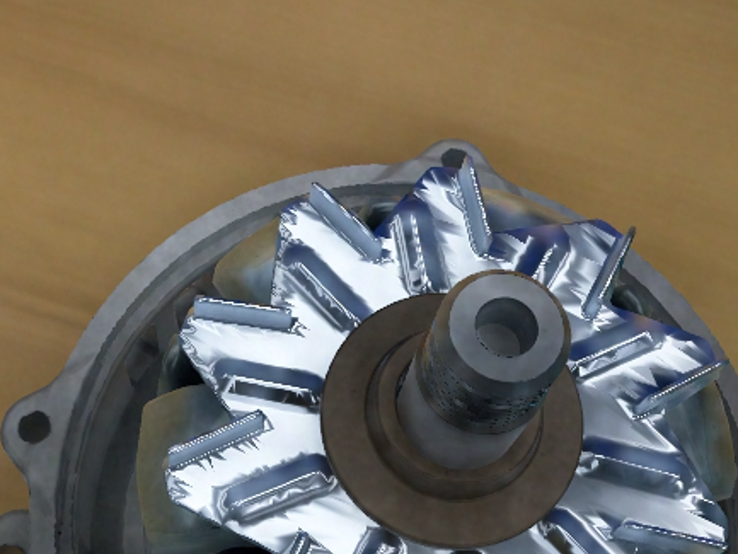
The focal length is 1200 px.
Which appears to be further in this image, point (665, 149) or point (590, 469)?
point (665, 149)

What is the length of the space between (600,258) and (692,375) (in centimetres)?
2.4

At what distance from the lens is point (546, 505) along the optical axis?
0.17 meters

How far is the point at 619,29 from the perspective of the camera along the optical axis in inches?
10.81

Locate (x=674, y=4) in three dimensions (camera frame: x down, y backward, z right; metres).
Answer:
(-0.061, -0.274, 0.069)

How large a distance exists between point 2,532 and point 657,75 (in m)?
0.17

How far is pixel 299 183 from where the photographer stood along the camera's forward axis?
0.24 metres

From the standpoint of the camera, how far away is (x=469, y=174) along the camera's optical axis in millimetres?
185

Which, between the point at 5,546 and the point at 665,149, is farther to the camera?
the point at 665,149

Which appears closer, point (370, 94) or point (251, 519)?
point (251, 519)

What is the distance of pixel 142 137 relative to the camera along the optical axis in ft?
0.90

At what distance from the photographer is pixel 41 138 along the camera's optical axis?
0.28 meters

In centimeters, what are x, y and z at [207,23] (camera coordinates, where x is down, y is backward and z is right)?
(-5.9, -27.5, -3.7)

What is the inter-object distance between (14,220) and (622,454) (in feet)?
0.52

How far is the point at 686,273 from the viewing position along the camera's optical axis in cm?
27.4

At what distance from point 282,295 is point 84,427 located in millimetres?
61

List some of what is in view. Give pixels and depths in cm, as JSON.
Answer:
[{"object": "dark flanged ring", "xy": [425, 517], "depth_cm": 16.6}]

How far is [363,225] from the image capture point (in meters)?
0.18
